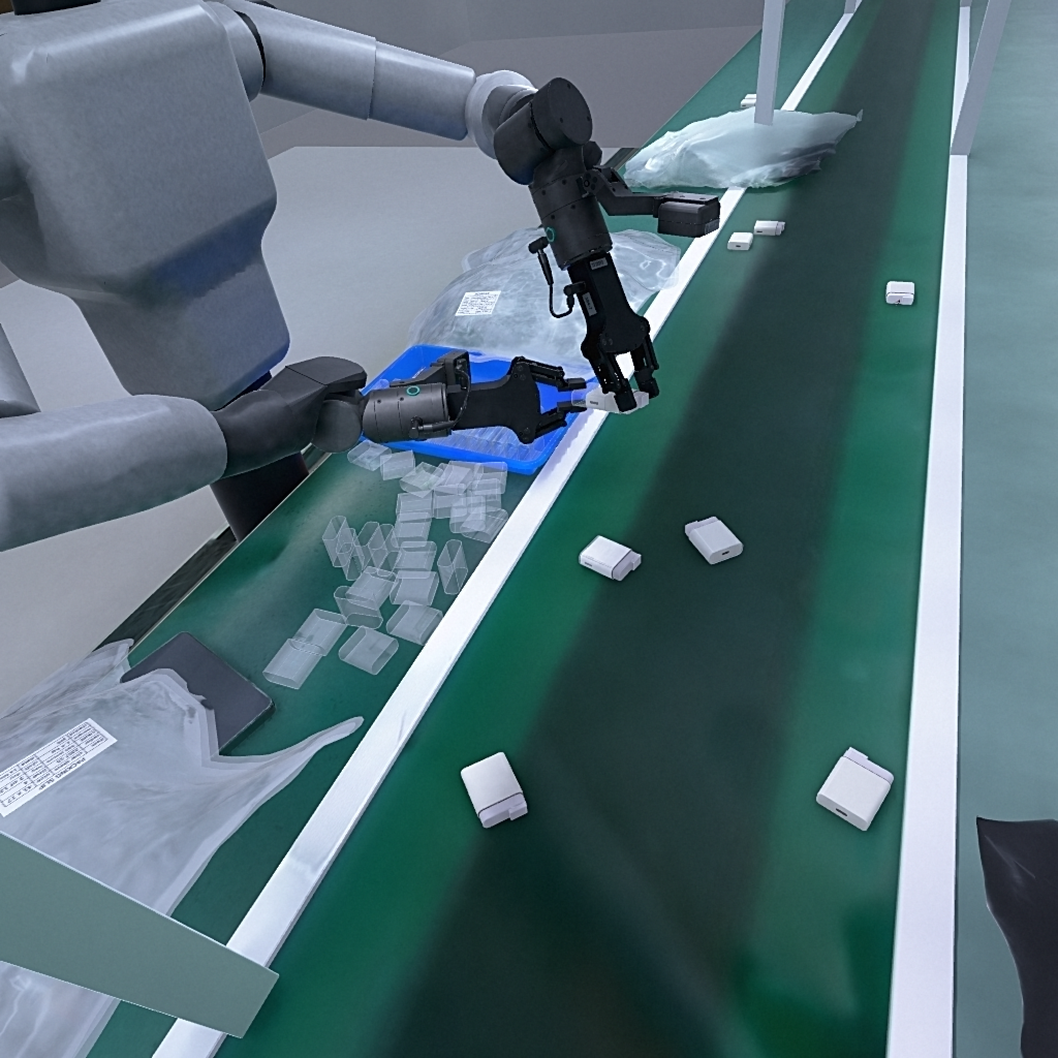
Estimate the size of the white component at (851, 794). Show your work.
Actual size ≈ 5.2 cm
Endpoints: (839, 816), (872, 762)
Size in the image = √((872 - 839)² + (816 - 762)²) = 63 px
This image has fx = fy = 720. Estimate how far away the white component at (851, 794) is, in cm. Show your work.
Distance = focal length × actual size / size in the image = 720 × 5.2 / 63 = 59.4 cm
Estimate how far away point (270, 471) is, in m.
0.96
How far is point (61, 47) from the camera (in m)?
0.59
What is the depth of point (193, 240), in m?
0.73
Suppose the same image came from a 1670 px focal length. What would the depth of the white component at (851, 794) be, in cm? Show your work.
Distance = focal length × actual size / size in the image = 1670 × 5.2 / 63 = 137.8 cm
